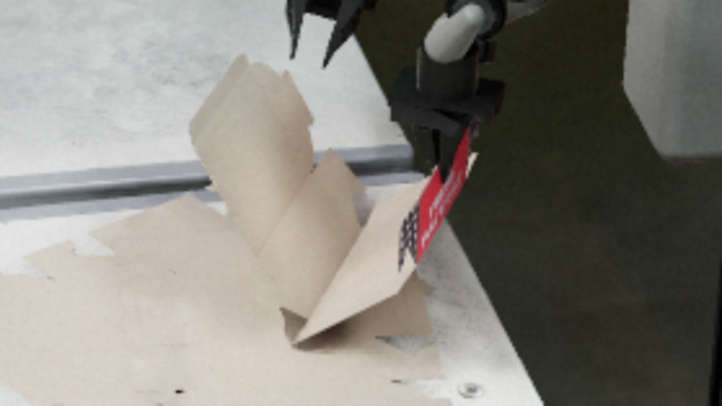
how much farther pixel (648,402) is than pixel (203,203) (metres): 1.28
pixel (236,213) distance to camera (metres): 3.76
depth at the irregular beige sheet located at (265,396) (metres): 3.66
